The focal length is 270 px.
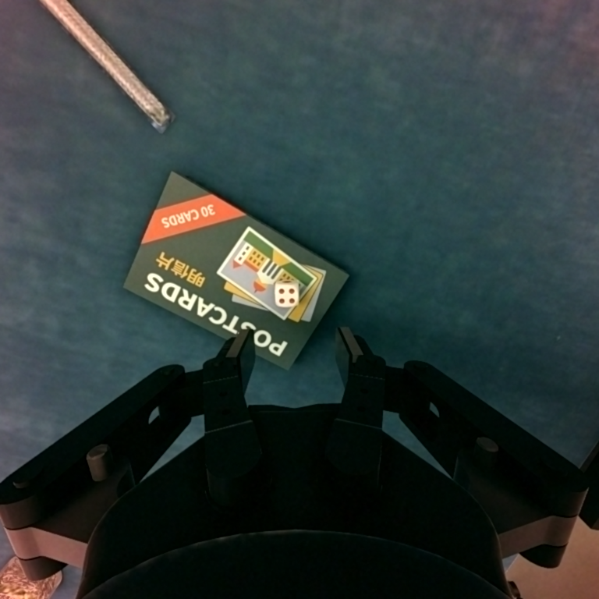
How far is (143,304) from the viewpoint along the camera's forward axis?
0.740ft

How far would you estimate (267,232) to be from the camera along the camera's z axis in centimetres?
19.4

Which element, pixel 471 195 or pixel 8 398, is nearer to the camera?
pixel 471 195

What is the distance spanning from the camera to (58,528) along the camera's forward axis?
59 millimetres

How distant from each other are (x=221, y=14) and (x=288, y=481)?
0.848 feet

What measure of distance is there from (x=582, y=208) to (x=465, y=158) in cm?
10.2

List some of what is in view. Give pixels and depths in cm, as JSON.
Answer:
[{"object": "dark box", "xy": [228, 253], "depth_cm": 19.8}, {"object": "white die", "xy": [287, 296], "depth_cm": 18.9}, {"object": "long thin tube", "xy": [85, 38], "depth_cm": 17.2}]

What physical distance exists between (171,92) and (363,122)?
0.446ft

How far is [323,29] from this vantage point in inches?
6.96

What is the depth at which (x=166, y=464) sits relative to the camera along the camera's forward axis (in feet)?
0.223

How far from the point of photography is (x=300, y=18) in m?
0.175

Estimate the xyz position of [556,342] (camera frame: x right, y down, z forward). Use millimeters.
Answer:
(227, 38, 237)

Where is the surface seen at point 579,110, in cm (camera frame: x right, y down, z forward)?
(19.8, -13.4, 19.0)

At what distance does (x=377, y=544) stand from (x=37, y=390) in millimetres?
336

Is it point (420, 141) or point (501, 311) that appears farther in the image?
point (501, 311)

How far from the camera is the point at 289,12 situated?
17.4 cm

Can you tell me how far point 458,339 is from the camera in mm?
235
